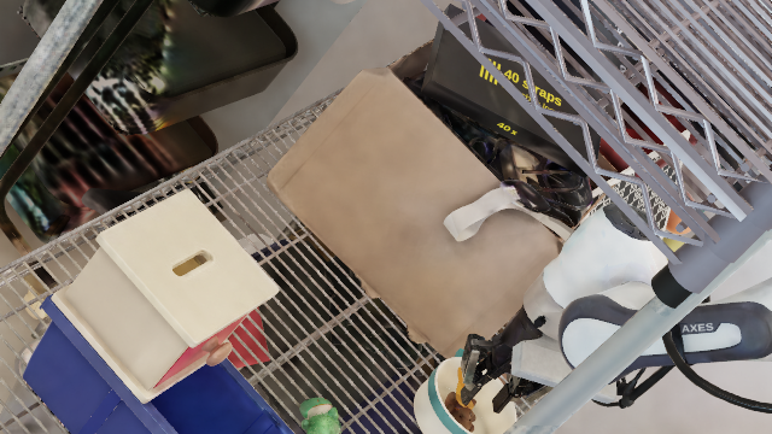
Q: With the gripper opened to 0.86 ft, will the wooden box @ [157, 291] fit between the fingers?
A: yep
